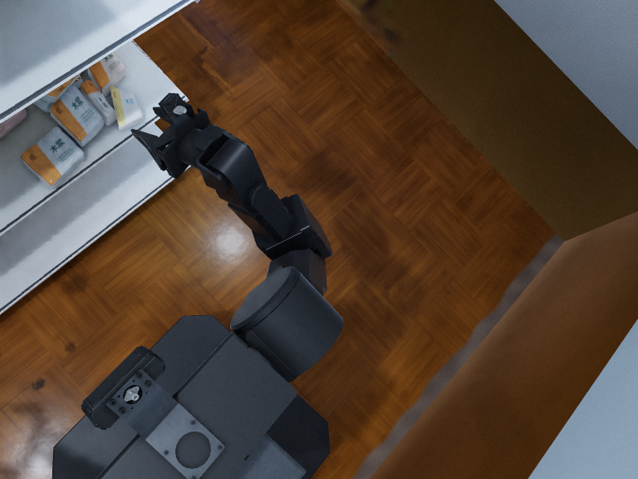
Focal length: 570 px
Question: If I'm looking through this camera, how far away is the point at [493, 125]? Use m. Use a full sentence.
Answer: The depth of the point at [493, 125] is 2.30m.

Question: The point at [559, 194] is how far from the camera? Use m. Use a full sentence.
Answer: In this image, the depth of the point at [559, 194] is roughly 2.29m.

Question: distance camera the point at [111, 274]
Use m. Use a full sentence.
Answer: From where the picture was taken, the point at [111, 274] is about 1.92m away.

Question: Please report the distance between the lens and the point at [395, 397]. Use m. Use a full sentence.
Answer: Relative to the camera, the point at [395, 397] sits at a depth of 2.06m.

Question: how far the point at [493, 125] from the point at [395, 397]
Use m. Use a full sentence.
Answer: The direct distance between the point at [493, 125] and the point at [395, 397] works out to 1.15m.

Question: Measure the straight-line distance from the point at [566, 208] to the point at [364, 101]. Use m. Use a full sentence.
Answer: A string stretched from the point at [566, 208] to the point at [364, 101] would measure 0.94m.

Question: Estimate the camera's range to the point at [364, 101]. Use m. Use a full sentence.
Answer: Looking through the camera, the point at [364, 101] is about 2.38m away.

